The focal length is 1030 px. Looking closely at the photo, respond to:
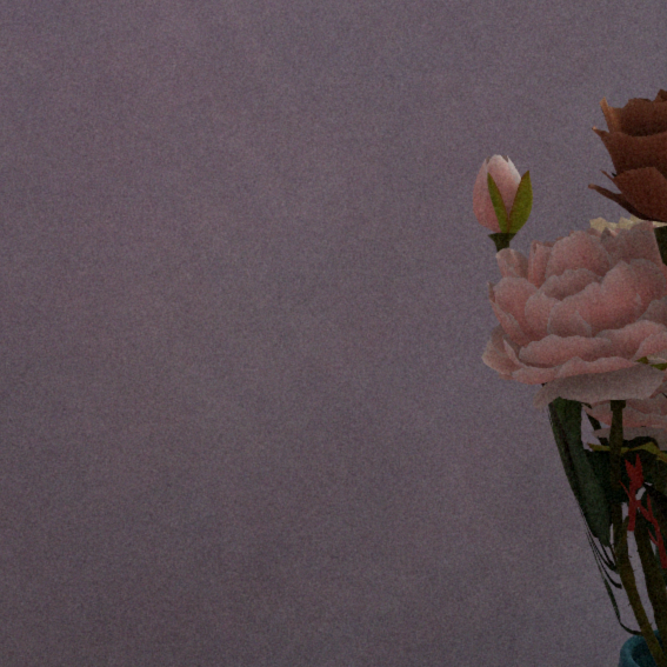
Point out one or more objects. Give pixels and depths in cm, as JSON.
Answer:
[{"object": "pink rose stem", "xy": [601, 306], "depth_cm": 31.2}]

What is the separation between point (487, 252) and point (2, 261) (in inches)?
14.08

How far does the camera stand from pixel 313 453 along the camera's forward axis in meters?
0.675

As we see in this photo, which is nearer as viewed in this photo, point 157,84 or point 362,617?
point 157,84

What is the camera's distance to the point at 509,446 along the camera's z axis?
2.586 feet

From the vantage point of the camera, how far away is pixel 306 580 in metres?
0.681

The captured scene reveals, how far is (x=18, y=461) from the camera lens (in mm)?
556

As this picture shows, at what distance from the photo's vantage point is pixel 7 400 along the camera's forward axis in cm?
55.0

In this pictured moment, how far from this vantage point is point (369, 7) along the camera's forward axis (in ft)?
2.197

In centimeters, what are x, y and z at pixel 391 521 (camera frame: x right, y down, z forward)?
(4.1, 13.2, 72.1)

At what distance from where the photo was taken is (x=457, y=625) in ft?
2.529

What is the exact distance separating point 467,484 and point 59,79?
409 mm

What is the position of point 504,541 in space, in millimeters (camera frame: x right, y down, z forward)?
(132, 162, 794)

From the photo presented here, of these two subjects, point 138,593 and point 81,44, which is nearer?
point 81,44

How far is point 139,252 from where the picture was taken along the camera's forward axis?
1.927ft

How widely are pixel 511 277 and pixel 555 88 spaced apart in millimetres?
495

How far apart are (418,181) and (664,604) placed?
40.1 cm
